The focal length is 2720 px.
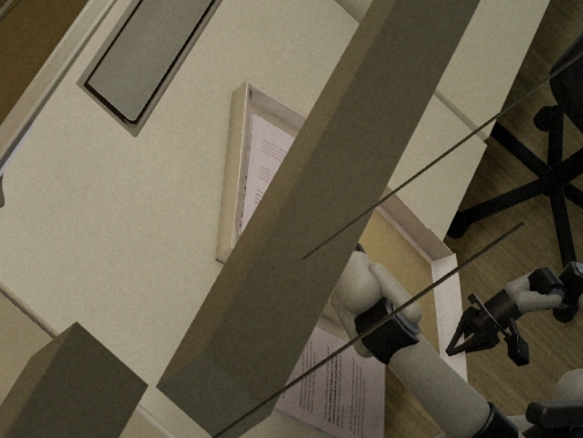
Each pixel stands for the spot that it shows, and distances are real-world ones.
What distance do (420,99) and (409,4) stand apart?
0.382ft

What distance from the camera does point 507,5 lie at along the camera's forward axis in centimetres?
569.1

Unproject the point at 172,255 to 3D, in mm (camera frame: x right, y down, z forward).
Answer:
(-205, 64, 4675)

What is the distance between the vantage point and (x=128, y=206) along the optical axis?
4.665m

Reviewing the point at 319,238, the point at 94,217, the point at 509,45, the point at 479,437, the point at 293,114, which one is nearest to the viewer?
the point at 319,238

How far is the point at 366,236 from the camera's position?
14.724 ft

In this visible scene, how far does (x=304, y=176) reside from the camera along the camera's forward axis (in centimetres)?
245.5

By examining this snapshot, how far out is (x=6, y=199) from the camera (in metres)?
4.487

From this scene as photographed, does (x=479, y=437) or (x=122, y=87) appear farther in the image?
(x=122, y=87)

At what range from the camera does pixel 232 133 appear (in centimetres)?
490.5

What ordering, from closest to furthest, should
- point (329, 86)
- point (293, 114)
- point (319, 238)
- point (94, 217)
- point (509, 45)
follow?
point (319, 238) < point (329, 86) < point (94, 217) < point (293, 114) < point (509, 45)

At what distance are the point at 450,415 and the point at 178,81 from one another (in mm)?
1140

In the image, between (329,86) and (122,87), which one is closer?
(329,86)

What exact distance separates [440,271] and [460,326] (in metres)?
0.137

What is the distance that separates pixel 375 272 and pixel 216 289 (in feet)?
5.302

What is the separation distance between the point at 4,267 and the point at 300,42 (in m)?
1.003

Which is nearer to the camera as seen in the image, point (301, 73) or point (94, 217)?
point (94, 217)

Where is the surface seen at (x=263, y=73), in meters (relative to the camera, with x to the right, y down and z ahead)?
(-0.052, -0.271, 5.069)

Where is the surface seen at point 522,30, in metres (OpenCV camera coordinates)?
(0.483, -0.393, 5.680)

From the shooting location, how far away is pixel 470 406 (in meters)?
4.003

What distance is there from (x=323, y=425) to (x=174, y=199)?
1.549 feet

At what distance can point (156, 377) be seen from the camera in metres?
4.510

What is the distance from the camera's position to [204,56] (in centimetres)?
498.5
